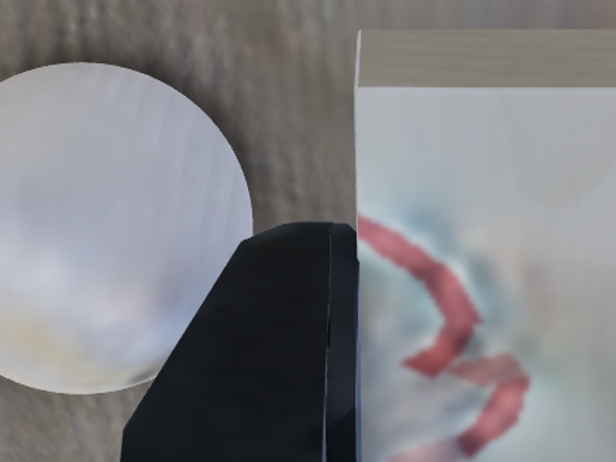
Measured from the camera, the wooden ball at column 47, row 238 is 7.8 inches away.
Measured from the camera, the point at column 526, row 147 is 5.9 inches away.
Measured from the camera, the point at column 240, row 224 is 8.3 inches away.
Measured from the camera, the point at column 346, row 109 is 9.1 inches away.
